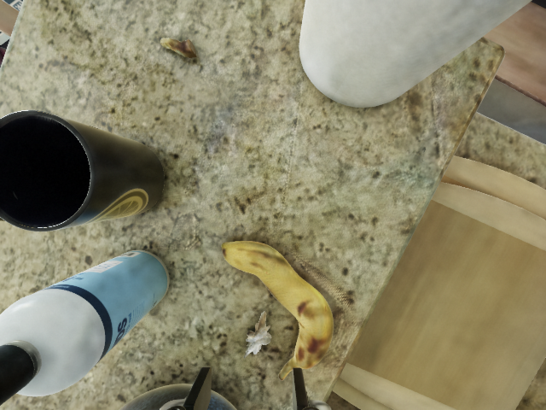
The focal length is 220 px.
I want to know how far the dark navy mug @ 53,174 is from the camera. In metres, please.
roughly 0.204 metres

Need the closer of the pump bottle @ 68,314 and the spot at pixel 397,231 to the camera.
the pump bottle @ 68,314

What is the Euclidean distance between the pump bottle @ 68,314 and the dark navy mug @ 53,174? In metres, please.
roughly 0.136 metres

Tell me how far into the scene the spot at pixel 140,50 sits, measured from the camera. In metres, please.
roughly 0.239 metres

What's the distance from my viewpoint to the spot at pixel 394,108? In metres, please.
roughly 0.242 metres

